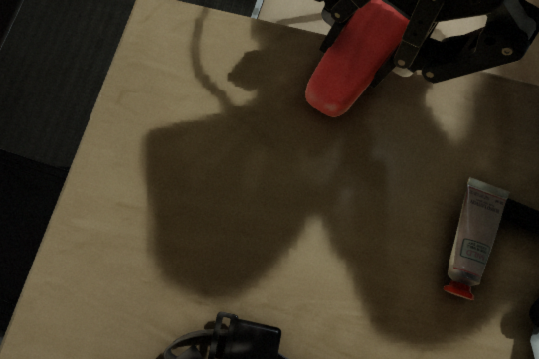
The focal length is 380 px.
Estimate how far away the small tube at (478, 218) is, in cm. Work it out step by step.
Actual size ~ 7.3 cm
Edge pixels: (458, 282), (489, 184)
Size in the image = sqrt((489 - 458)**2 + (282 - 184)**2) = 103 px
Depth = focal length * actual size / size in the image = 380 * 7.3 / 103 = 26.9 cm
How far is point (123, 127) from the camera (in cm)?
29.9
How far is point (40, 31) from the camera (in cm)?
120.5
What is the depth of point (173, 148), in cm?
29.4
